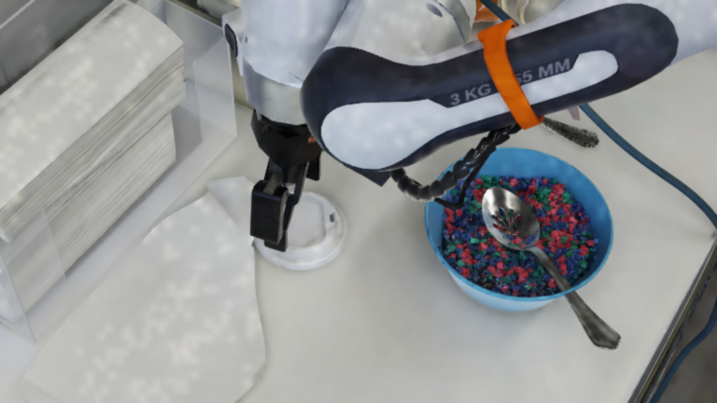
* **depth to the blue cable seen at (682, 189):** 43 inches
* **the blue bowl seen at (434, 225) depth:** 42 inches
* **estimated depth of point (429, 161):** 46 inches
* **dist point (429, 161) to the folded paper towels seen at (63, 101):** 16 inches
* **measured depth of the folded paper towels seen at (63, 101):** 37 inches
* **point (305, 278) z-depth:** 42 inches
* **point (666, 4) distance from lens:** 27 inches
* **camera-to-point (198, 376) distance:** 40 inches
